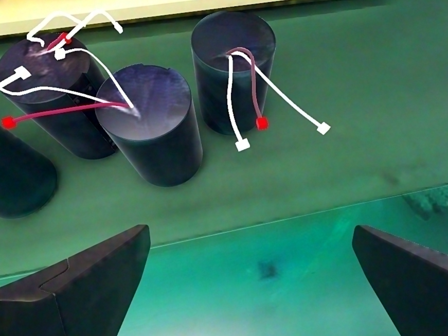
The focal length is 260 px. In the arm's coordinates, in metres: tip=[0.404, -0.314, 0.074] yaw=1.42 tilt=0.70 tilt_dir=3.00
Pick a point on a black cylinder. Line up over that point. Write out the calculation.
Black cylinder: at (147, 105)
Where the gripper would land: (238, 262)
Gap right in the image ≈ -0.074 m
Gap up in the image ≈ 0.111 m
Image right, in the arm's axes = (cos(yaw), sin(yaw)) = (cos(1.42), sin(1.42)) = (0.150, 0.989)
Image up, in the arm's axes = (-sin(yaw), cos(yaw)) = (-0.989, 0.150)
Move = gap right × image right + gap up × image up = -0.074 × (0.150, 0.989) + 0.111 × (-0.989, 0.150) = (-0.121, -0.057) m
Target = tip + move = (0.404, -0.314) + (-0.121, -0.057) = (0.283, -0.371) m
Distance to move = √((-0.121)² + (-0.057)²) = 0.134 m
Lined up to begin with (within 0.02 m)? 0.134 ≥ 0.02, so no
